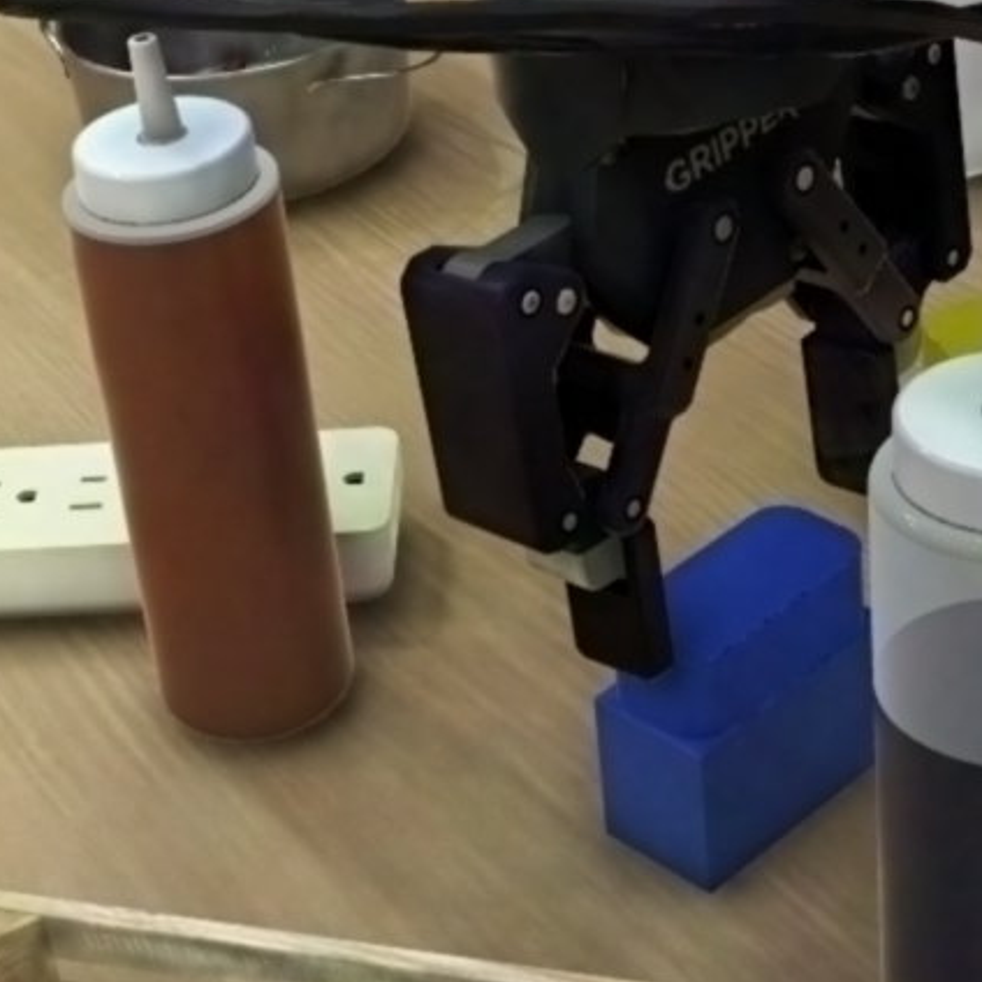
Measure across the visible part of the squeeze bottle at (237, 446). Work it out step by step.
Real size ~ 4.8 cm
Opposite edges: (113, 467), (319, 433)
Size in the image = sqrt((319 - 113)**2 + (467 - 433)**2) = 209 px
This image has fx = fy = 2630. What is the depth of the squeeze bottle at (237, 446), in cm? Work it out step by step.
Depth = focal length * real size / size in the image = 2630 * 4.8 / 209 = 60.4 cm
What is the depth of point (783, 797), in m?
0.573
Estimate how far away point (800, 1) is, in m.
0.385
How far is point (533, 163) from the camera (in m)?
0.508
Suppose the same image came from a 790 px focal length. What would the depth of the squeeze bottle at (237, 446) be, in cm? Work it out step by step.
Depth = focal length * real size / size in the image = 790 * 4.8 / 209 = 18.1 cm
